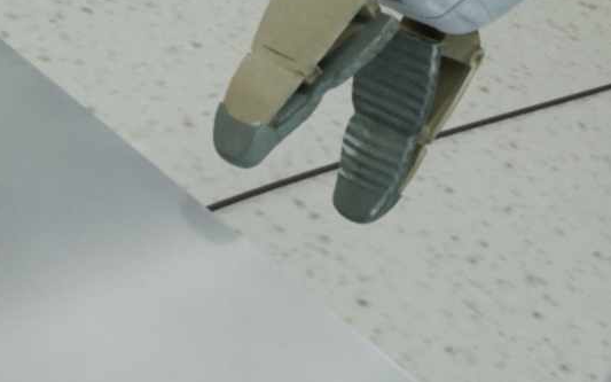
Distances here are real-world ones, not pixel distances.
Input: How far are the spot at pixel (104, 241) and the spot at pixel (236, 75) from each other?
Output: 86mm
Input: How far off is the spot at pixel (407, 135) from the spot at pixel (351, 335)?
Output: 98mm
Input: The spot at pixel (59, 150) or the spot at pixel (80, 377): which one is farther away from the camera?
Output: The spot at pixel (59, 150)
